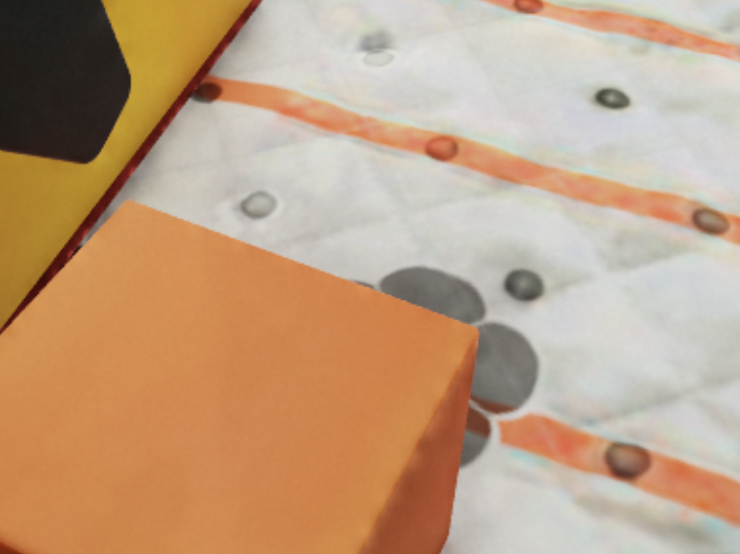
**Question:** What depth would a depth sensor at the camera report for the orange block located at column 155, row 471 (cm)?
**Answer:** 13.0

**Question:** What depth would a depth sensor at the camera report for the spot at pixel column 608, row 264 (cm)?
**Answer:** 23.6

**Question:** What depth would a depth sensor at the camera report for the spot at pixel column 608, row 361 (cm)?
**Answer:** 21.7

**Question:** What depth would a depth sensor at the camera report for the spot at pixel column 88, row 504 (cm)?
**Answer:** 12.7

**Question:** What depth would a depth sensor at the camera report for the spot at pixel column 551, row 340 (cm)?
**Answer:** 22.0

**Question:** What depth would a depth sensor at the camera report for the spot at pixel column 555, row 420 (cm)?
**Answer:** 20.8

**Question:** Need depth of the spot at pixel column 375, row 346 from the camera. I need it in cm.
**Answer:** 14.5

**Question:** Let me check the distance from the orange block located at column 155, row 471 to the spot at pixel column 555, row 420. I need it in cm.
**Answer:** 10.0

